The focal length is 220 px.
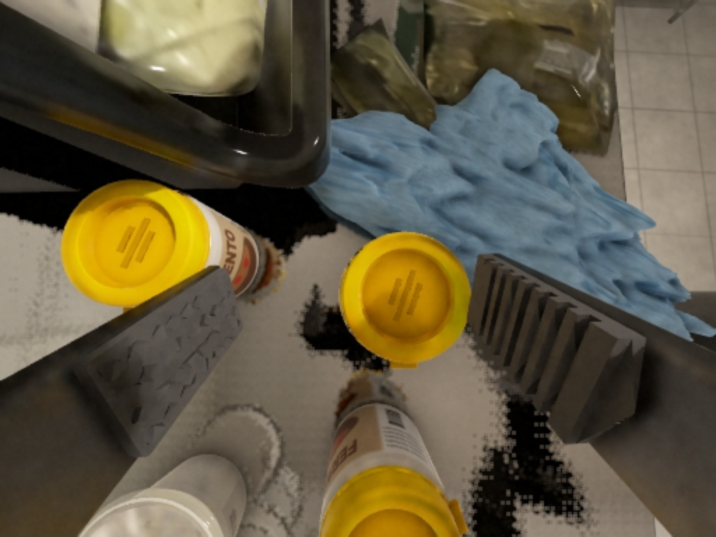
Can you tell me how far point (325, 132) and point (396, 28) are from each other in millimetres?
152

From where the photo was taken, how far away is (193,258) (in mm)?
91

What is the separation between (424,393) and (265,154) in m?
0.162

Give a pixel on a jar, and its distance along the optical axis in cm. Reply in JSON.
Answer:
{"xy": [238, 246], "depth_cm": 12.2}

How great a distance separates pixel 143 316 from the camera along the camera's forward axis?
1.67 inches

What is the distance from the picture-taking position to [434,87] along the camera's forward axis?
15.7 cm

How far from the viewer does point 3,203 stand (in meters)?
0.152

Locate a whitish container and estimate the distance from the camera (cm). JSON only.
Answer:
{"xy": [218, 490], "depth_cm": 11.7}

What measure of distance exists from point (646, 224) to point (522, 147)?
0.078 meters

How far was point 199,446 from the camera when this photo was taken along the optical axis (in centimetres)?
13.8

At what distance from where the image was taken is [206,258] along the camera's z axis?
0.318 feet

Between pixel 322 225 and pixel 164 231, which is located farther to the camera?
pixel 322 225

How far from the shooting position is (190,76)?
0.091 m

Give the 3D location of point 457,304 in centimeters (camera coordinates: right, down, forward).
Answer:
(4.0, 1.4, 8.8)

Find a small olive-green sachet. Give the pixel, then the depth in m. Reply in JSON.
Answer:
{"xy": [357, 65], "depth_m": 0.156}

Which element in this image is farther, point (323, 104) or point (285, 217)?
point (285, 217)

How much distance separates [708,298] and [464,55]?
412mm

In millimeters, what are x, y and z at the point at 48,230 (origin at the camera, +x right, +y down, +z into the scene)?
(-212, -26, 151)

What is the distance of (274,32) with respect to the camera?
11.8 cm

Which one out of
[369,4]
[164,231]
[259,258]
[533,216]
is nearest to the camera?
[164,231]
